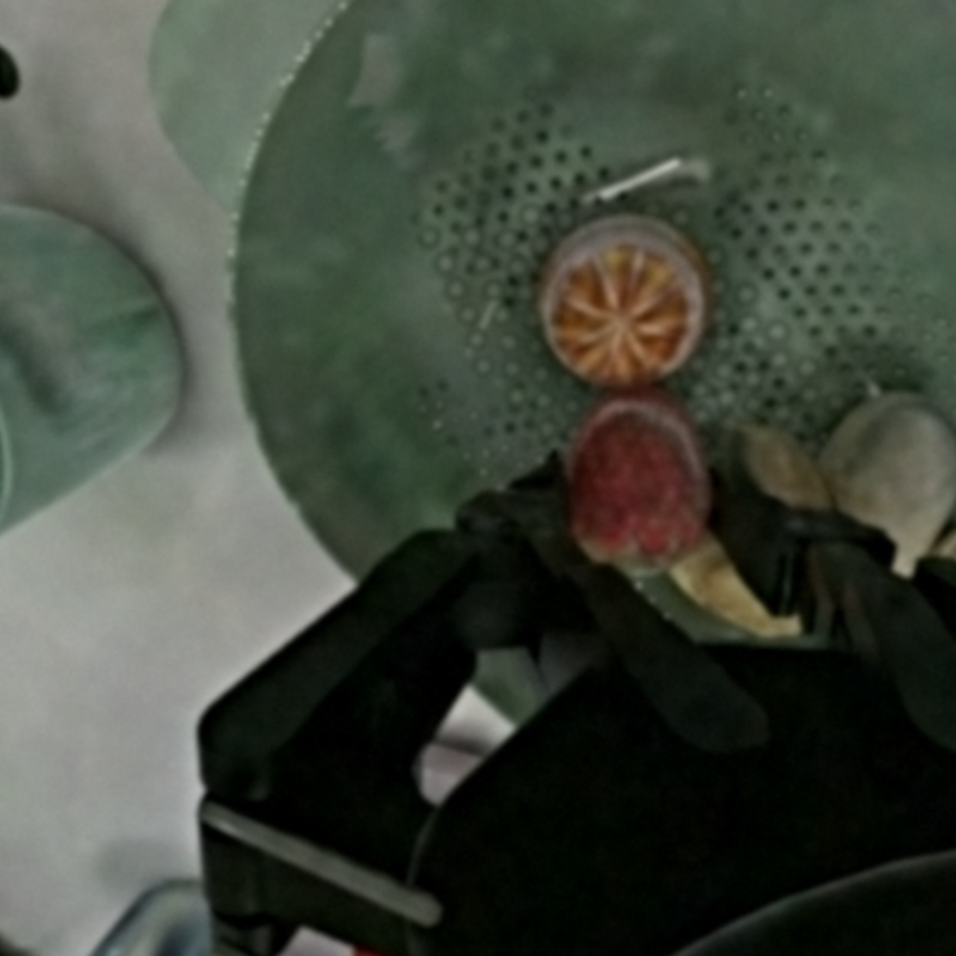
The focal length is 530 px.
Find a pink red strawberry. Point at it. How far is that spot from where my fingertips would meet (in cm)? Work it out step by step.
Where the fingertips would meet: pixel (630, 478), depth ≈ 19.3 cm
Pink red strawberry: pixel (665, 500), depth ≈ 15.7 cm
Ahead = object depth - fingertip depth = 15.7 - 19.3 = -3.6 cm
Right of the fingertips ≈ 0.6 cm
Down from the fingertips ≈ 0.2 cm
Straight-line distance = √(ahead² + right² + down²) = √((-3.6)² + 0.6² + 0.2²) = 3.7 cm
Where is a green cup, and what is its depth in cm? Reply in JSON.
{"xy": [46, 352], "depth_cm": 17.2}
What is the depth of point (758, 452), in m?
0.172
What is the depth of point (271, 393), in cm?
13.3
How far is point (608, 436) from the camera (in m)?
0.164
